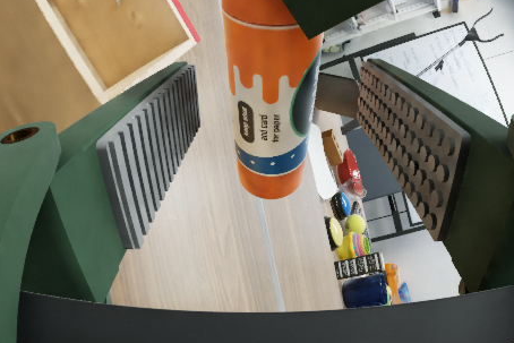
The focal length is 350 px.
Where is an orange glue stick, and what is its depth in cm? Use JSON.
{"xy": [271, 113], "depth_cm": 9.9}
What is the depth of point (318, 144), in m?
0.96
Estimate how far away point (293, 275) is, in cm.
47.7
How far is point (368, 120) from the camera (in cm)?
10.6
